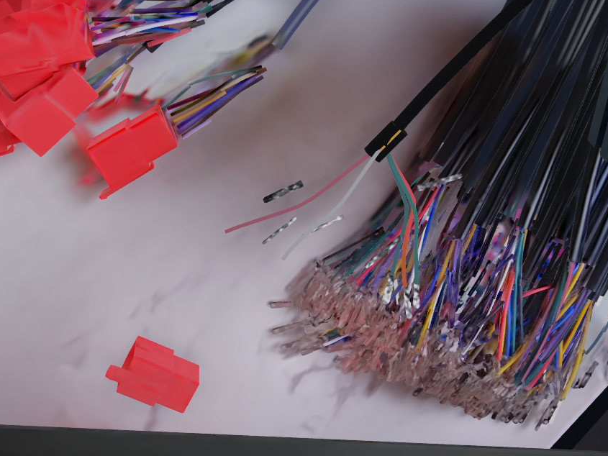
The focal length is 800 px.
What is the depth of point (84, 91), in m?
0.262
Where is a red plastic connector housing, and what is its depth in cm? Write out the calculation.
Position in the image: (162, 383)
Opposite edges: (142, 402), (165, 346)
Size in pixels = sqrt((165 - 142)^2 + (402 - 346)^2) = 61 px
True size: about 2.4 cm
Distance from the camera = focal length * true size / size in pixels = 800 * 2.4 / 61 = 31.5 cm
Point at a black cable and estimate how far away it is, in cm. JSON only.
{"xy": [480, 41], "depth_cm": 26.8}
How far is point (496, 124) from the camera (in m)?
0.294
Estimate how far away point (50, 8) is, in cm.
24.4
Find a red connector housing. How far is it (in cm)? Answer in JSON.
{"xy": [126, 142], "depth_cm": 27.9}
